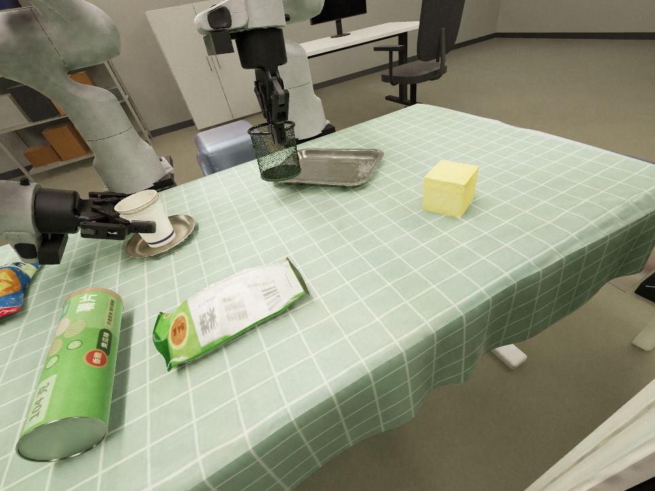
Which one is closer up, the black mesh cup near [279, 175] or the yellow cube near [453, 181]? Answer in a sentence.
Measured from the camera, the closer of the black mesh cup near [279, 175] and the yellow cube near [453, 181] is the yellow cube.
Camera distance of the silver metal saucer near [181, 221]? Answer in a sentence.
The camera depth at the silver metal saucer near [181, 221] is 663 mm.
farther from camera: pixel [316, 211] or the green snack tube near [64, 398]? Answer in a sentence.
Between the green snack tube near [64, 398] and pixel [316, 211], the one that lies farther from the camera is pixel [316, 211].
